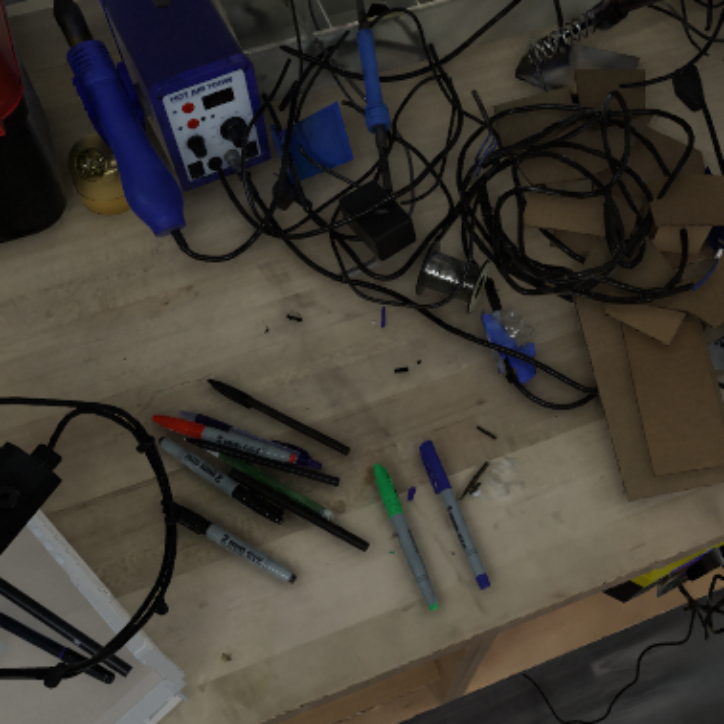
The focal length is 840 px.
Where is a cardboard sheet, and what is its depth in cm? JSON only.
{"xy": [659, 372], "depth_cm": 75.7}
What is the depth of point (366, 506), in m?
0.73
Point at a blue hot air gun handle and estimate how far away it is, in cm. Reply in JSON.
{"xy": [161, 213], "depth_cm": 78.0}
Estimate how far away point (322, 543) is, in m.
0.72
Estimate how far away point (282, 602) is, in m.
0.70
